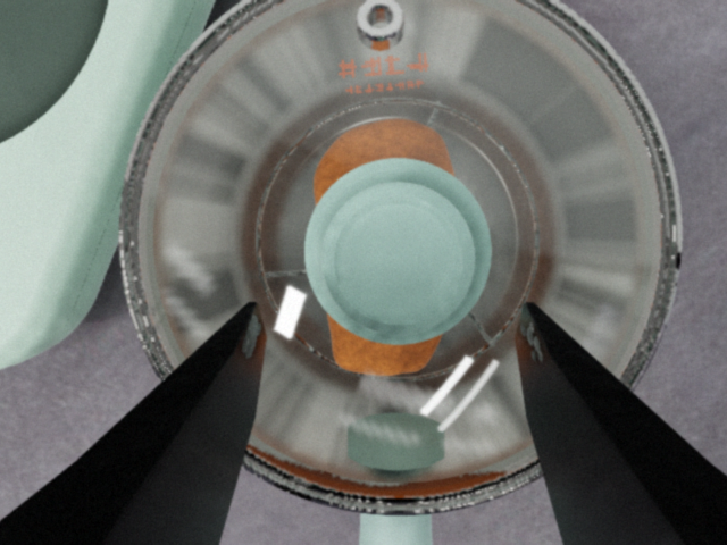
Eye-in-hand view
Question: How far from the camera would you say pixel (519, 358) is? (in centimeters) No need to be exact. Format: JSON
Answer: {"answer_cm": 9}

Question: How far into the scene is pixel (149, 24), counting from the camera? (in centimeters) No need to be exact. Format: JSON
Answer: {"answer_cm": 17}

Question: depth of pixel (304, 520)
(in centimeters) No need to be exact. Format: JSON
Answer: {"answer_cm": 25}

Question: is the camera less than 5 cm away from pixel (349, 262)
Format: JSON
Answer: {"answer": false}

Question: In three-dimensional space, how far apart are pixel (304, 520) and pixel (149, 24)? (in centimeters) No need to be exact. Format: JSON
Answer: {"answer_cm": 24}

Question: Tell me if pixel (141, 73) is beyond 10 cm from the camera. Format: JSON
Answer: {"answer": true}

